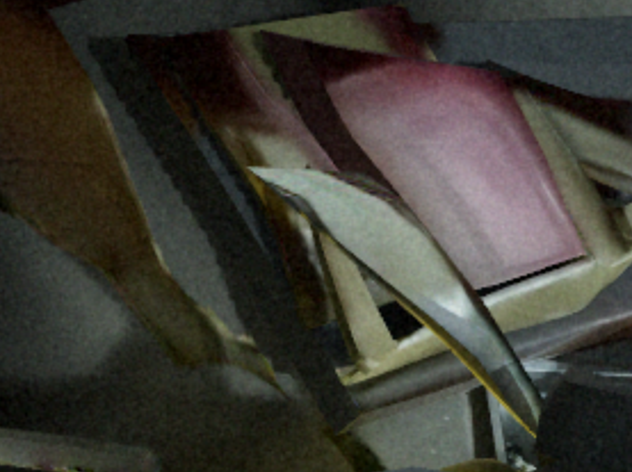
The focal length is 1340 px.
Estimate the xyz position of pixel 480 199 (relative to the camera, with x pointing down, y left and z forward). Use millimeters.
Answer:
(-31, -141, 1149)

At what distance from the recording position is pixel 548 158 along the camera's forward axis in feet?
4.04

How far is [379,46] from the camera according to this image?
1.33m

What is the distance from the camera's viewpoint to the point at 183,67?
1.25 m

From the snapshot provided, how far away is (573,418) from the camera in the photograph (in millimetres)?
728

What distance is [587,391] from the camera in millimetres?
741

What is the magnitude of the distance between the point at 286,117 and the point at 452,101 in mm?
156

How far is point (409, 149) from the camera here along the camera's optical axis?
115.9 cm

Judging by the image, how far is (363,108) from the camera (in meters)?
1.17

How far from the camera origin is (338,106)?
1176mm

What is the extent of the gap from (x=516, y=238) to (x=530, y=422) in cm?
34.4

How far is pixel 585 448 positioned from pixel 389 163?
1.616 feet

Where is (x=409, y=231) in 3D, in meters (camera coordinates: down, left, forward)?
(-0.003, -0.060, 0.855)

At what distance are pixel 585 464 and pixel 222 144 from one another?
0.61 metres

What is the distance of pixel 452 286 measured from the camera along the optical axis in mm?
842

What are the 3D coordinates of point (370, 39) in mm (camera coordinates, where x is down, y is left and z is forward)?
(-195, -55, 1330)

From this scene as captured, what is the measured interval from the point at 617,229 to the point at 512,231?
5.57 inches
